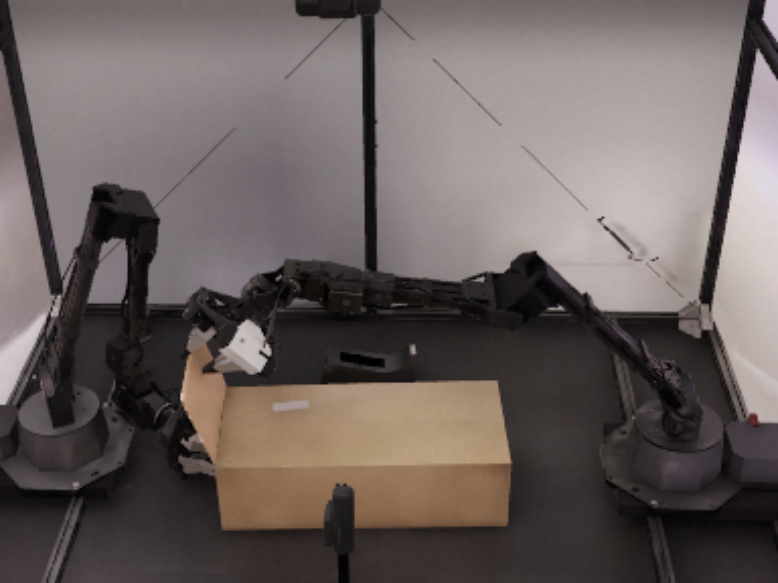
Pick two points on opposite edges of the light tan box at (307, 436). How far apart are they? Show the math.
True span ≈ 43.9 cm
Edges: (198, 436), (506, 436)
Span in the image = 506 − 198 = 308 px
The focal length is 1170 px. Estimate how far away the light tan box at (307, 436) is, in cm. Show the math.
Depth = focal length × true span / span in the image = 1170 × 43.9 / 308 = 166.8 cm
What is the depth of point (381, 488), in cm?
166.1
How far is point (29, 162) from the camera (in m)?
2.036
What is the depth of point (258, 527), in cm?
171.1
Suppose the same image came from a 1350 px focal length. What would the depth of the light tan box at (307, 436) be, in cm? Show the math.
Depth = focal length × true span / span in the image = 1350 × 43.9 / 308 = 192.4 cm
